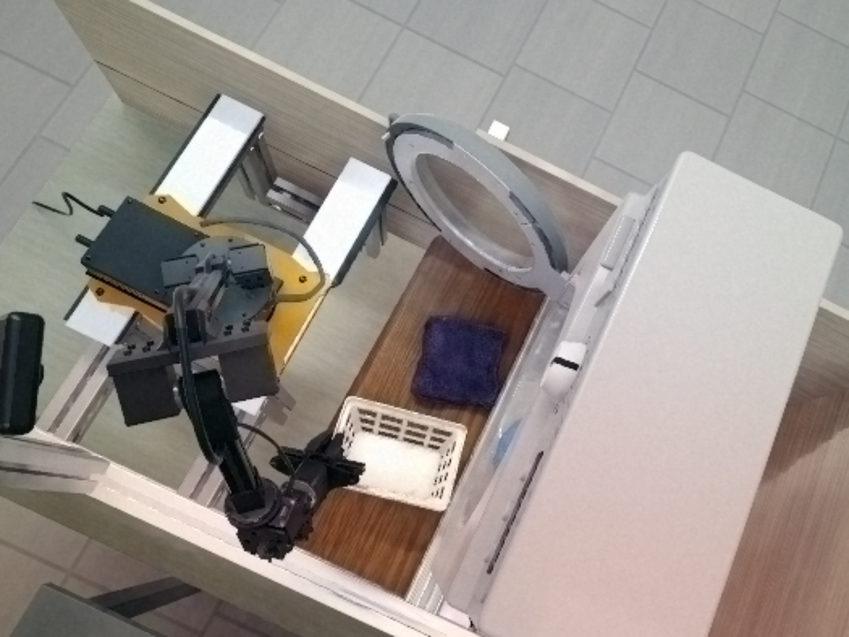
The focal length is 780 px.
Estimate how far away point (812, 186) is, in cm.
219.0
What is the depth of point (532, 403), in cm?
63.5
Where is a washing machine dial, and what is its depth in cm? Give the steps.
Pixel: (557, 383)
Edges: (548, 397), (576, 342)
Size in the image = sqrt((576 - 548)**2 + (397 - 342)**2) = 62 px
Actual size ~ 4.6 cm
Depth = focal length * actual size / size in the image = 780 * 4.6 / 62 = 57.9 cm
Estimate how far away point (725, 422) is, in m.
0.55
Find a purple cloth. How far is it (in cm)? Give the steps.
Pixel: (471, 364)
Edges: (451, 404), (469, 322)
Size in the image = sqrt((469 - 451)**2 + (404 - 322)**2) = 84 px
Actual size ~ 10.9 cm
Depth = focal length * actual size / size in the image = 780 * 10.9 / 84 = 101.2 cm
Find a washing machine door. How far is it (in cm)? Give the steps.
Pixel: (479, 212)
Edges: (391, 113), (564, 286)
Size in the image = sqrt((564 - 391)**2 + (286 - 113)**2) = 245 px
Actual size ~ 25.9 cm
Depth = focal length * actual size / size in the image = 780 * 25.9 / 245 = 82.5 cm
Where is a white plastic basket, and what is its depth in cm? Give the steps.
Pixel: (403, 484)
Edges: (384, 497), (405, 410)
Size in the image = sqrt((405 - 384)**2 + (497 - 410)**2) = 89 px
Actual size ~ 10.3 cm
Depth = focal length * actual size / size in the image = 780 * 10.3 / 89 = 90.3 cm
